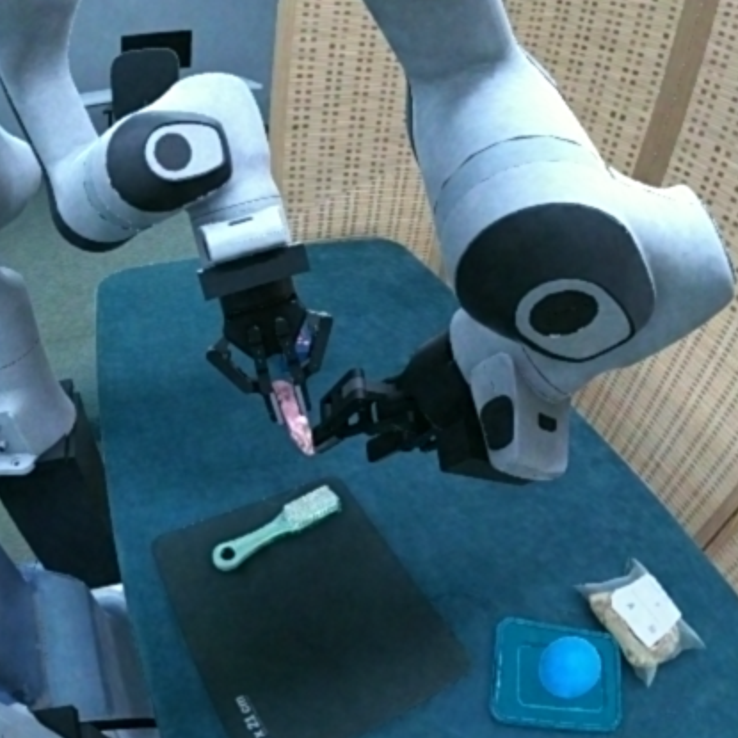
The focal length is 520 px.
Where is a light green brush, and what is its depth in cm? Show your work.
Position in the image: (312, 513)
Edge pixels: (213, 561), (337, 496)
Size in the image = √((337 − 213)² + (561 − 496)²) = 140 px
True size ≈ 16.0 cm
Distance from the camera = focal length × true size / size in the image = 520 × 16.0 / 140 = 59.4 cm
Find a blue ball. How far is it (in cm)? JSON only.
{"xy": [578, 674], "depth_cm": 43.7}
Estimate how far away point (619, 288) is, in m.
0.204
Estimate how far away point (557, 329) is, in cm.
22.9
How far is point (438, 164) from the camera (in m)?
0.231
